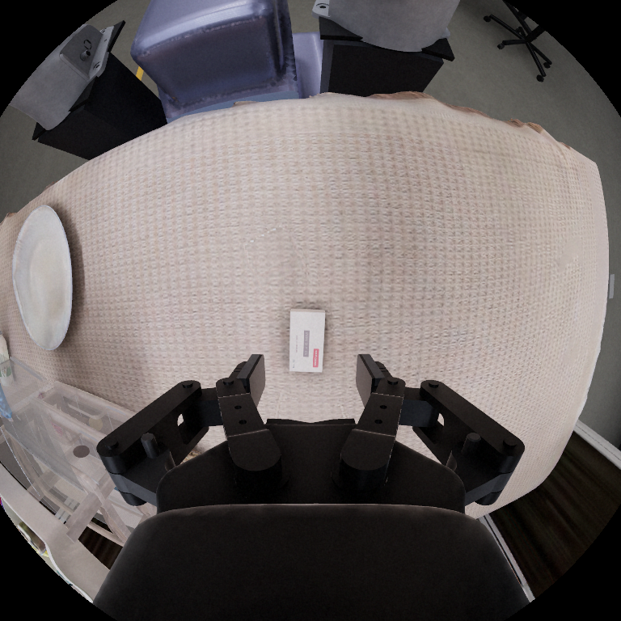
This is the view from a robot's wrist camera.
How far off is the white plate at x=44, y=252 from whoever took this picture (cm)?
roughly 20.6 centimeters
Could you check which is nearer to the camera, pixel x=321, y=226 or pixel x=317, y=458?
pixel x=317, y=458
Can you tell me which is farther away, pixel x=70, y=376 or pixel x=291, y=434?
pixel x=70, y=376
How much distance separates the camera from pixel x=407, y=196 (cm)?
roughly 21.0 centimeters
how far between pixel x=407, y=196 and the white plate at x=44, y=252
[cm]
roughly 47.1 centimeters
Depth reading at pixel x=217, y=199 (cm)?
roughly 20.9 centimeters
